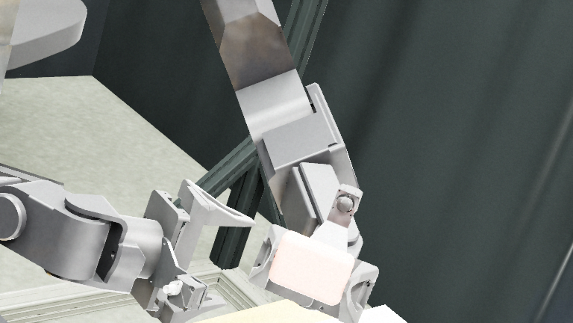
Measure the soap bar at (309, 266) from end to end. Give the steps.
Real size: about 7.7 cm
Edges: (276, 253), (346, 282)
Size in pixels = sqrt((346 - 276)^2 + (282 - 253)^2) = 76 px
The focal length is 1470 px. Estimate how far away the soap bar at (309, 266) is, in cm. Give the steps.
Depth = focal length * real size / size in pixels = 1470 * 7.7 / 76 = 148.9 cm
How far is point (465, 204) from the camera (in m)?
3.07
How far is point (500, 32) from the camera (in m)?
3.00
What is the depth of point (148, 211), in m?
1.43
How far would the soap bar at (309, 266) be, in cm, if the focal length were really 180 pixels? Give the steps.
Depth = focal length * real size / size in pixels = 180 * 7.7 / 76 = 18.2 cm
